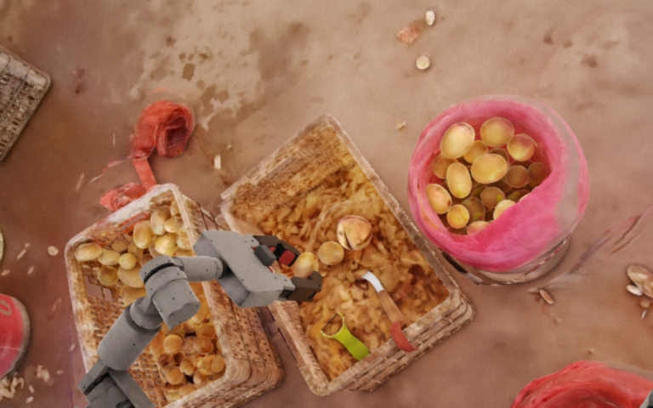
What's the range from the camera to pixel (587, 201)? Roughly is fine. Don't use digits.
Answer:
One hundred nineteen centimetres.
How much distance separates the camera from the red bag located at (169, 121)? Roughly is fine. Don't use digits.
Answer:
Two hundred two centimetres.
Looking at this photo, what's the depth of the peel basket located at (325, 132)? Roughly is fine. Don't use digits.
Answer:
One hundred fifty-seven centimetres.
